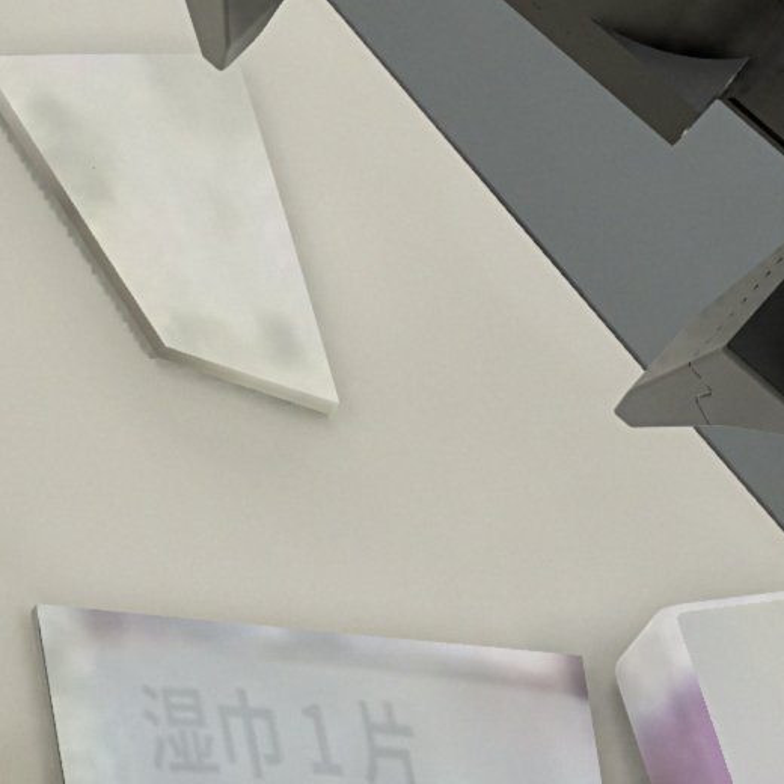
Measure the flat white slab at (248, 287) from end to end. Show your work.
Real span ≈ 7.8 cm
Opposite edges: (99, 54), (330, 414)
Apparent span = √((330 - 99)² + (414 - 54)²) = 428 px
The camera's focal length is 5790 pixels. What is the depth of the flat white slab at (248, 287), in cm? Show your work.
Depth = focal length · real span / apparent span = 5790 · 7.8 / 428 = 105.5 cm
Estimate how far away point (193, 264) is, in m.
0.99
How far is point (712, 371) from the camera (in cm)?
83.0
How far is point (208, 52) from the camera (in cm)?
88.4
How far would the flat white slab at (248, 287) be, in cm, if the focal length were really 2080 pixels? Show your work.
Depth = focal length · real span / apparent span = 2080 · 7.8 / 428 = 37.9 cm
